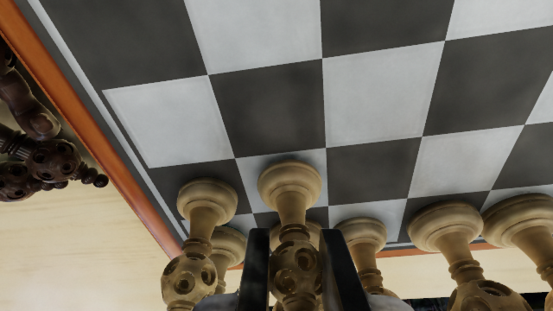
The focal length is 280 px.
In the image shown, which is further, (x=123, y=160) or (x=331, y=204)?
(x=331, y=204)

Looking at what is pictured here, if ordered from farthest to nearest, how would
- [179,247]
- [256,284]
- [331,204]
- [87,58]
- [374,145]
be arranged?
[179,247] → [331,204] → [374,145] → [87,58] → [256,284]

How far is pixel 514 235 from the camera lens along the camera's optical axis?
14.2cm

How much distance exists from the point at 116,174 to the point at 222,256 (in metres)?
0.07

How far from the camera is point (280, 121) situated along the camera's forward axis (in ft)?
0.37

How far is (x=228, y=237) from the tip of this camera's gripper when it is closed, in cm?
6.0

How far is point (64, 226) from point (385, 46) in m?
0.22

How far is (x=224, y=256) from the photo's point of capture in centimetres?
15.1

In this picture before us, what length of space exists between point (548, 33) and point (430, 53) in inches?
1.42

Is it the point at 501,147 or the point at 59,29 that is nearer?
the point at 59,29

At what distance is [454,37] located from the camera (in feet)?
0.30

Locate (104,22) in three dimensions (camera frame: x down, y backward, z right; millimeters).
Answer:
(-41, -87, -53)

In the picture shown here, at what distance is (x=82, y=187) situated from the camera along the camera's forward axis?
6.49 inches

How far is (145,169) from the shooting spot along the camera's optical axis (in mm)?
129

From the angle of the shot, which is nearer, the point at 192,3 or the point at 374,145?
the point at 192,3

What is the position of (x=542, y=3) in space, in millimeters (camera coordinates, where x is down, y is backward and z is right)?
(-46, -85, 80)

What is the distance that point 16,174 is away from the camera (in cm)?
14.0

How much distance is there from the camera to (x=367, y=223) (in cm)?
14.9

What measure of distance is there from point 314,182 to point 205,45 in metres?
0.07

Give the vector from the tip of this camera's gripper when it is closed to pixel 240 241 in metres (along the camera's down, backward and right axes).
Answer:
(0.014, -0.054, -0.027)

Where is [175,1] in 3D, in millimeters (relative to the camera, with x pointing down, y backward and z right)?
(-46, -84, -30)

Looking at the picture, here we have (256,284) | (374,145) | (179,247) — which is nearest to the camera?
(256,284)

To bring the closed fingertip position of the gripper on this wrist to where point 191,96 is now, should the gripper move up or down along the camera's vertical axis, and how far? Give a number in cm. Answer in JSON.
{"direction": "up", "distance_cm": 5.5}

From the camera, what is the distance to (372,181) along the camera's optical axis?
0.443 ft

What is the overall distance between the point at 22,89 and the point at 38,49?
1.11 inches

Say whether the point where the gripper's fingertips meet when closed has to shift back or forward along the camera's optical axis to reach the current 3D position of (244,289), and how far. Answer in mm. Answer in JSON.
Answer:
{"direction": "back", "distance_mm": 30}

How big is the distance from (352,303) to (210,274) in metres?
0.06
